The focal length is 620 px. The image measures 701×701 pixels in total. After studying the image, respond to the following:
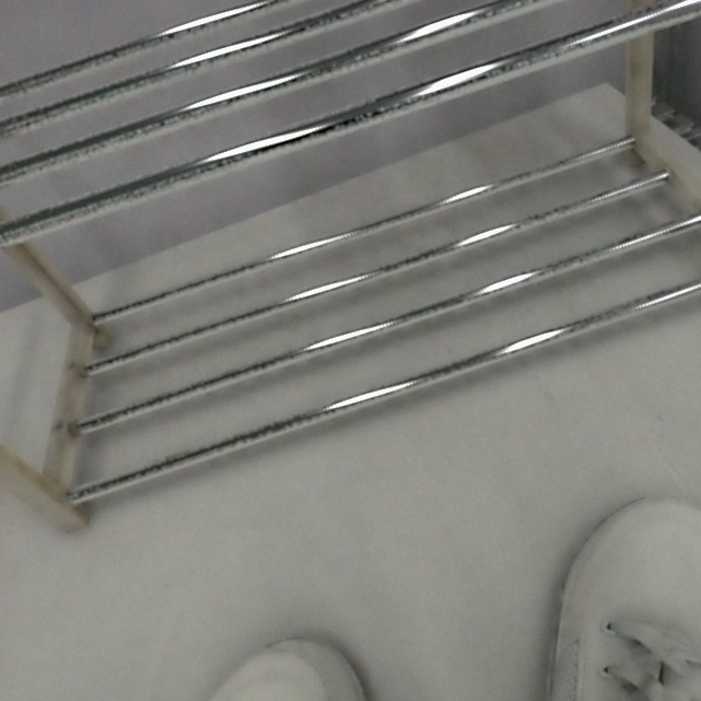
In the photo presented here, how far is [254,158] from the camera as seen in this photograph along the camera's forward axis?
26.6cm

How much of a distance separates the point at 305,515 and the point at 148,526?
0.104 meters

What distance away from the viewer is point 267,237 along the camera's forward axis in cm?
58.3

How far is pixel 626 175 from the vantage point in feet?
1.618

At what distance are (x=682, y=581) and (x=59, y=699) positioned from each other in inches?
12.59

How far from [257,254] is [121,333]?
131 mm

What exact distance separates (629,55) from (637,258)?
14.7 cm

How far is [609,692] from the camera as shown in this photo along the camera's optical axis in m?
0.197

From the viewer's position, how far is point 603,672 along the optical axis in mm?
204

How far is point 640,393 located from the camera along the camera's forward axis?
0.349 metres

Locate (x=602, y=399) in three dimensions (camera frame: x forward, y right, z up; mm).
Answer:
(354, 151, -30)

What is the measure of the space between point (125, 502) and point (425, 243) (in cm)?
29.4

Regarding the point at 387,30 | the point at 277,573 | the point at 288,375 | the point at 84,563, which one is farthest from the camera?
the point at 387,30

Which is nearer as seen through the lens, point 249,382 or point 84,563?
point 84,563

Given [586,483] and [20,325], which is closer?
[586,483]

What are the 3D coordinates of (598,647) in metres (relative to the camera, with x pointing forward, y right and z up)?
(0.215, 0.094, -0.113)

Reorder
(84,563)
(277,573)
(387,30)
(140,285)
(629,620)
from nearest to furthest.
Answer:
1. (629,620)
2. (277,573)
3. (84,563)
4. (387,30)
5. (140,285)

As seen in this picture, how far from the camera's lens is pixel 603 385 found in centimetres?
36.1

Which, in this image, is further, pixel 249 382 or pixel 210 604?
pixel 249 382

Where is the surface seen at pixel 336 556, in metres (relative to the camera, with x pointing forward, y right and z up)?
(0.339, -0.007, -0.116)

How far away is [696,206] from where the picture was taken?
40.7cm

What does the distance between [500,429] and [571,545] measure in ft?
0.280

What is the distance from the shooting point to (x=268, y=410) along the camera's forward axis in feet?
1.422
